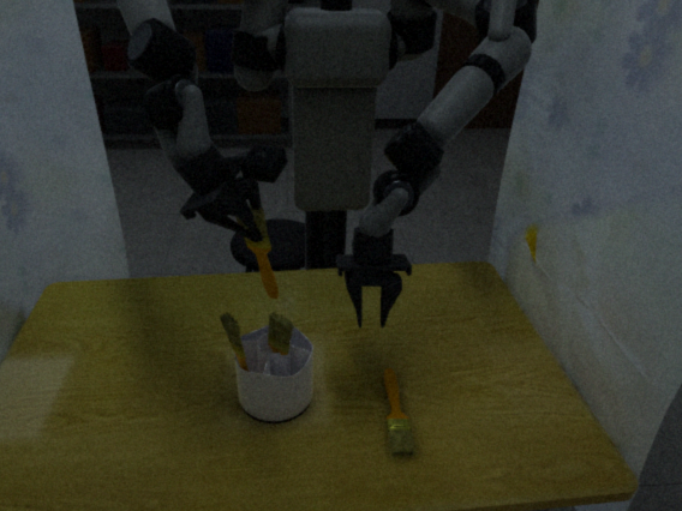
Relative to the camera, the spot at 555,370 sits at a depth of 976 millimeters.
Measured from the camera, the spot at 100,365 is 940 millimeters away.
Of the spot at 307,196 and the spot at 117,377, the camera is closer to the spot at 117,377.
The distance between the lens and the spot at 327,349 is 997 millimeters.
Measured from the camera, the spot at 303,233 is 1915 millimeters away.
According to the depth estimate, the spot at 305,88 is 1049 millimeters from the camera.
